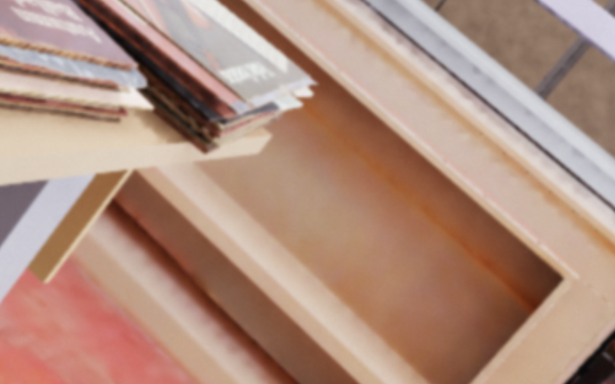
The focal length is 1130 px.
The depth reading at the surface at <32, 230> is 97 centimeters.
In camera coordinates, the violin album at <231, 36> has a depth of 115 centimeters.
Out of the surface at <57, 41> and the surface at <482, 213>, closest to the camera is the surface at <57, 41>.
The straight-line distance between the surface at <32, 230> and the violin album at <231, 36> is 31 centimeters.
